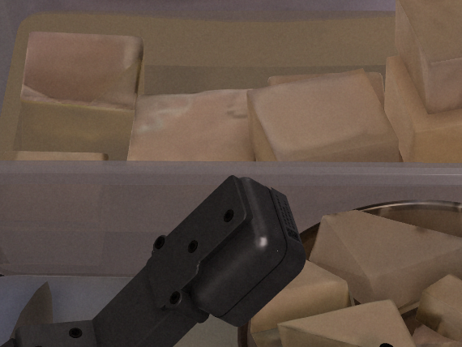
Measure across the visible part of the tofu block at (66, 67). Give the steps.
Physical span ≈ 7.4 cm
Edges: (25, 64), (140, 74)
Span in the image = √((140 - 25)² + (74 - 64)²) = 115 px
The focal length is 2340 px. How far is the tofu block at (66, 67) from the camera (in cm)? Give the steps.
Distance = focal length · physical span / span in the image = 2340 · 7.4 / 115 = 150.6 cm
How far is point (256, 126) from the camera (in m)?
1.394
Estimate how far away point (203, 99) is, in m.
1.461
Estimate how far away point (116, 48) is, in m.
1.501
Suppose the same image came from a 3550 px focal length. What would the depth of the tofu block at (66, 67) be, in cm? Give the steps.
Distance = focal length · physical span / span in the image = 3550 · 7.4 / 115 = 228.4 cm
